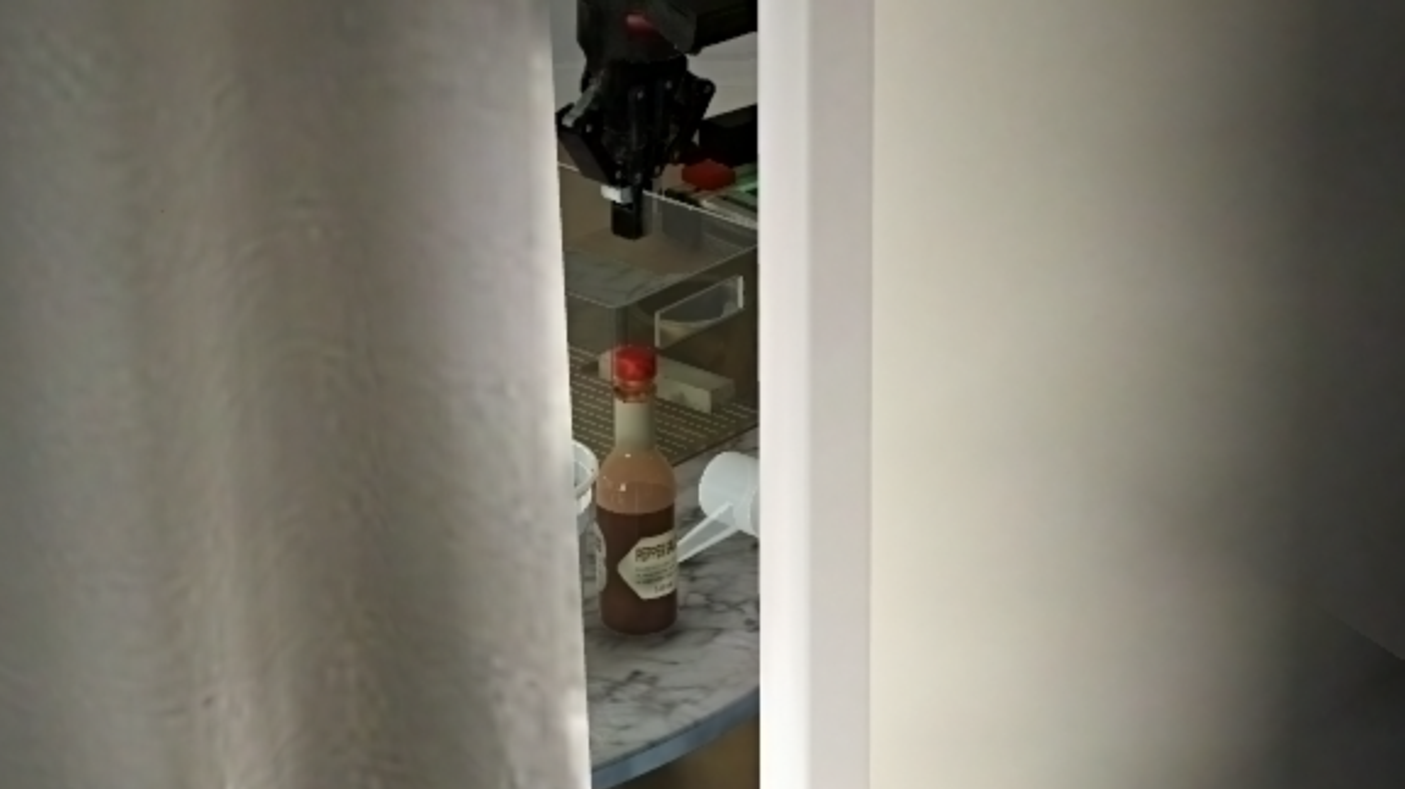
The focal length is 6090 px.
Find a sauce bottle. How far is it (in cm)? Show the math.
Pixel: (634, 506)
Opposite edges: (631, 381), (638, 634)
Size in the image = sqrt((638 - 631)**2 + (634 - 381)**2) = 253 px
True size ~ 15.8 cm
Depth = focal length * true size / size in the image = 6090 * 15.8 / 253 = 380.3 cm
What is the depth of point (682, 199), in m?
4.31
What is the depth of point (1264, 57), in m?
2.17
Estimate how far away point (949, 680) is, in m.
2.26
